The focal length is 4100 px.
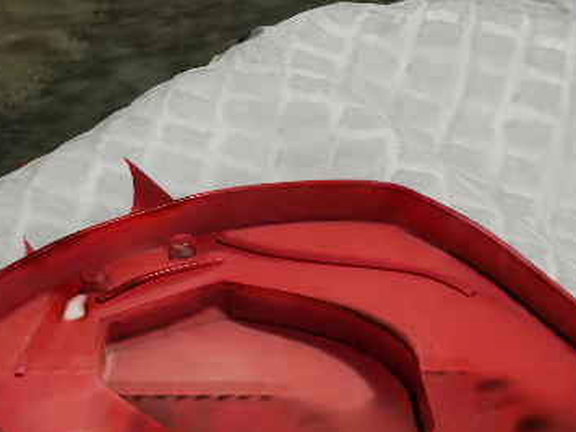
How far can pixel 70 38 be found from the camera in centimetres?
110.9

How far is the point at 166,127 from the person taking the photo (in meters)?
0.954

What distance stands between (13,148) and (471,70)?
5.12 inches

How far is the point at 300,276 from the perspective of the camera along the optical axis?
2.933ft

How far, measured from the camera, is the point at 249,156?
0.951m

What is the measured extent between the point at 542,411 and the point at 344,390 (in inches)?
2.01

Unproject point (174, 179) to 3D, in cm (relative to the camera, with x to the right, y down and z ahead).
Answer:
(-2.6, -0.8, 94.1)

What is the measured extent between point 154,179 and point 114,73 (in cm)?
14.8

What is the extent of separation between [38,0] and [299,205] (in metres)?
0.240

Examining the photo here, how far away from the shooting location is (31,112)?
1.065 metres

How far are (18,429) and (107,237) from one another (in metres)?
0.070

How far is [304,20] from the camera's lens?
98.9 cm

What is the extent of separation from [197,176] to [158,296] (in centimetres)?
5.9

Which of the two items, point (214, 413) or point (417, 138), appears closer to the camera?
point (214, 413)

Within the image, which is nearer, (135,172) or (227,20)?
(135,172)

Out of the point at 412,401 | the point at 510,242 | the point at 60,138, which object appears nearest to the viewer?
the point at 412,401

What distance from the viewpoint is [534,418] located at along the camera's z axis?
83.4 cm

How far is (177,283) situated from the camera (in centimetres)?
89.6

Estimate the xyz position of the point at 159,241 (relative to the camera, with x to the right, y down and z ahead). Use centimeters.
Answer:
(-2.9, 0.6, 91.1)

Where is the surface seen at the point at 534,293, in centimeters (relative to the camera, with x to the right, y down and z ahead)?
(5.2, 1.6, 87.1)

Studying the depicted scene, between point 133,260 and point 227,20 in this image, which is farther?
point 227,20

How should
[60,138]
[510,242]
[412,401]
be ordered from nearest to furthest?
1. [412,401]
2. [510,242]
3. [60,138]

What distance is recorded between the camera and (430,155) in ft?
3.120
